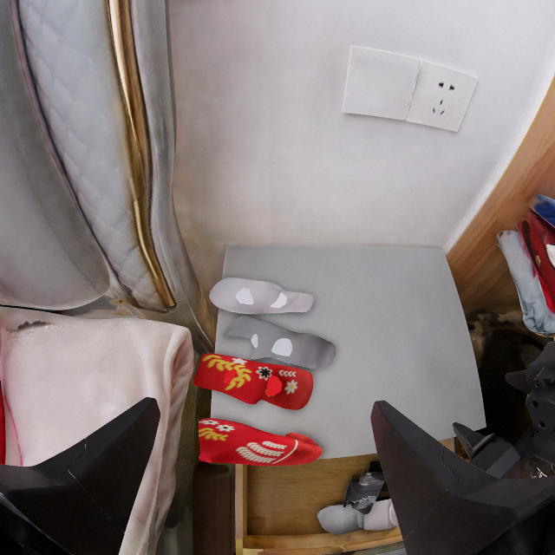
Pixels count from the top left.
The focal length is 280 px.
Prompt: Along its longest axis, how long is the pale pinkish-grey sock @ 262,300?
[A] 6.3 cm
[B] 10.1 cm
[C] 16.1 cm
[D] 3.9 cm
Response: C

